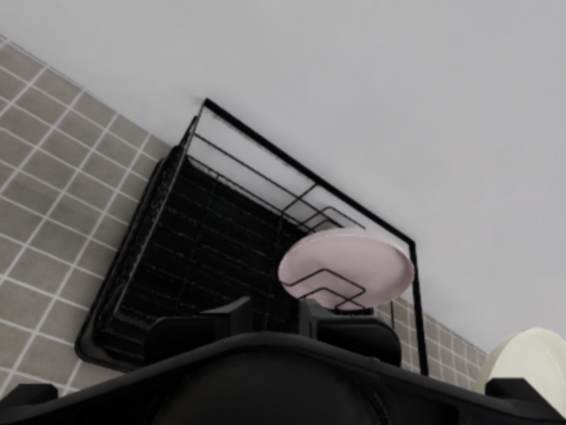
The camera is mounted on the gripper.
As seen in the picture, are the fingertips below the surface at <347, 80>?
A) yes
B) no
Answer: A
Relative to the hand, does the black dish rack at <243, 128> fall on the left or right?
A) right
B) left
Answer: B
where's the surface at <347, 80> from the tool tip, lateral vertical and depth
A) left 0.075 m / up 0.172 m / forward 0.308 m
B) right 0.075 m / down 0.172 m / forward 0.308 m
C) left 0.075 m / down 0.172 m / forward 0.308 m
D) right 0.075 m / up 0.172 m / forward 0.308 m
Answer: D
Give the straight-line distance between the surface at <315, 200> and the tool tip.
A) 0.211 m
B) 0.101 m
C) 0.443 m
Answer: C
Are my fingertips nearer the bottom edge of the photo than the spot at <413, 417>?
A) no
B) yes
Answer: A
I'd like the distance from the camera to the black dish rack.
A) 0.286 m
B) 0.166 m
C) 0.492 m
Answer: C
